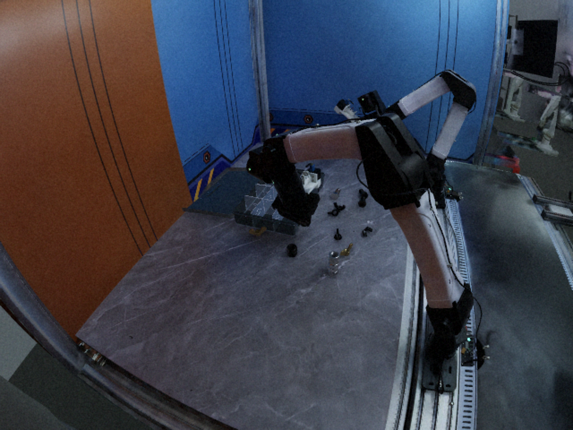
Of the two, the point at (437, 1) and the point at (354, 412), which is closest to the camera?
[A] the point at (437, 1)
[B] the point at (354, 412)
Answer: [B]
Which of the two, the point at (66, 351) or the point at (361, 231), is further from the camera?
[A] the point at (361, 231)
[B] the point at (66, 351)
Answer: [A]
Of the point at (200, 138) and the point at (192, 400), which sits deeper in the scene?
[A] the point at (200, 138)
[B] the point at (192, 400)
Answer: [A]
Given 1000 millimeters, is the point at (65, 305) nearer the camera than that?
[A] Yes
[B] No
Answer: [A]
Report the point-to-point distance between the point at (354, 412) and the point at (66, 351).
[A] 633 millimeters
[B] 1426 millimeters
[C] 950 millimeters
[D] 2140 millimeters
Answer: [A]
Compute the norm of the vector from the point at (200, 138) to the point at (361, 231).
[A] 612 millimeters
[B] 147 millimeters
[C] 380 millimeters
[D] 237 millimeters
Answer: [A]
